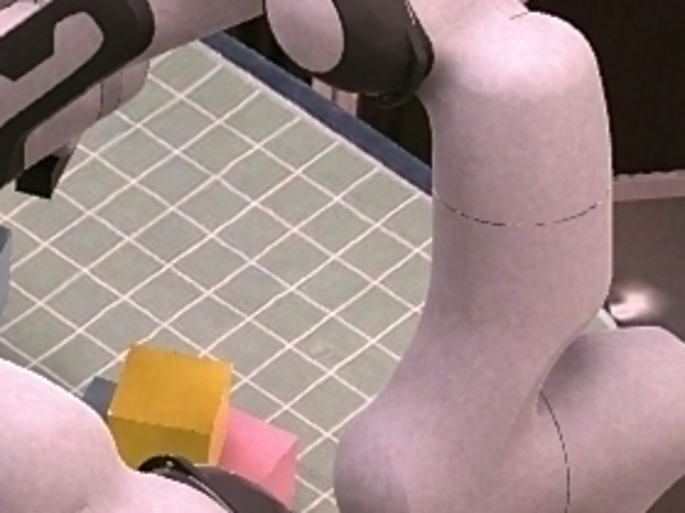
Is the surface at column 349, row 52 out past 180 cm from the camera? Answer yes or no.
=> Yes.
closer to camera: the surface at column 374, row 60 or the surface at column 364, row 276?
=> The surface at column 374, row 60.
Compare the depth of the surface at column 627, row 84 and the surface at column 509, row 192; which is closer to the camera?
=> The surface at column 509, row 192.
What depth does the camera see the surface at column 69, row 305 at?
=> 449 cm.
